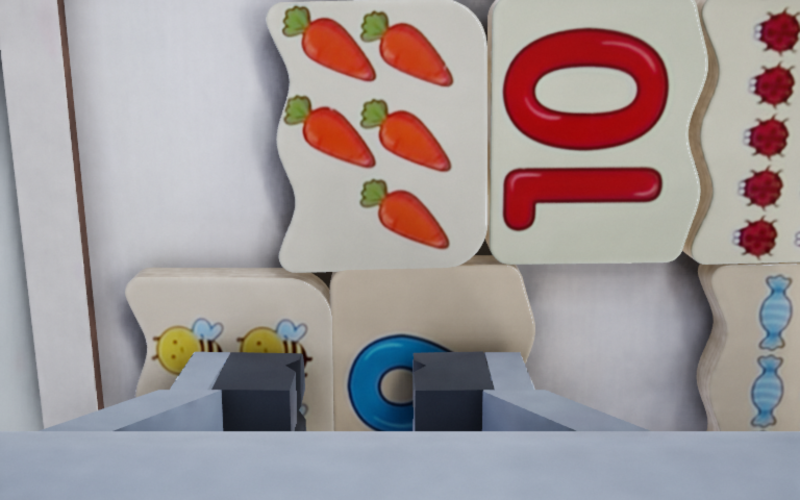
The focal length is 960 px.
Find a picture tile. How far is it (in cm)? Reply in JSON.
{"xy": [393, 176], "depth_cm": 12.7}
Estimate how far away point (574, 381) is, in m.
0.14
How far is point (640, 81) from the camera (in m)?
0.12
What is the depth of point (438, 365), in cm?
12.3
